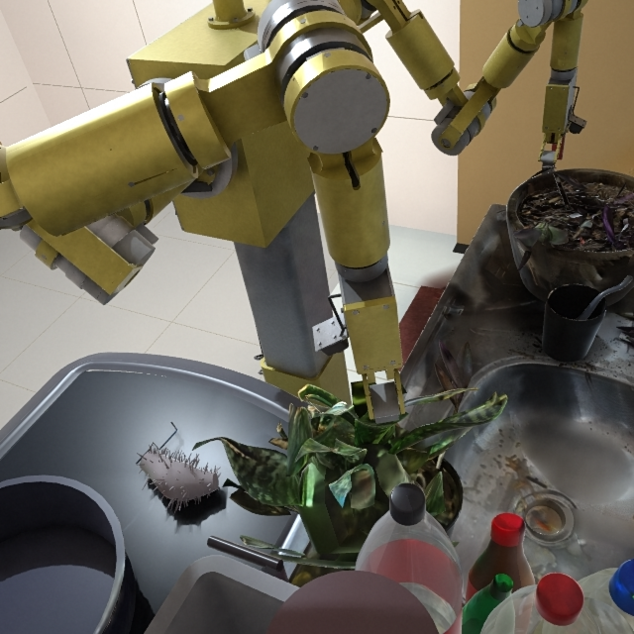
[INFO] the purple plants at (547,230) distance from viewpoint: 1.069m.
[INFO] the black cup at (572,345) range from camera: 1.050m.
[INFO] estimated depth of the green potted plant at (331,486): 0.669m.
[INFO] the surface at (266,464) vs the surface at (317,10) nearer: The surface at (317,10).
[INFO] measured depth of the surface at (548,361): 1.091m.
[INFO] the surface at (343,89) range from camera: 0.382m.
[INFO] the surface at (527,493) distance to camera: 1.042m.
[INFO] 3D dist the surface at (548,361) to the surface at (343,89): 0.826m.
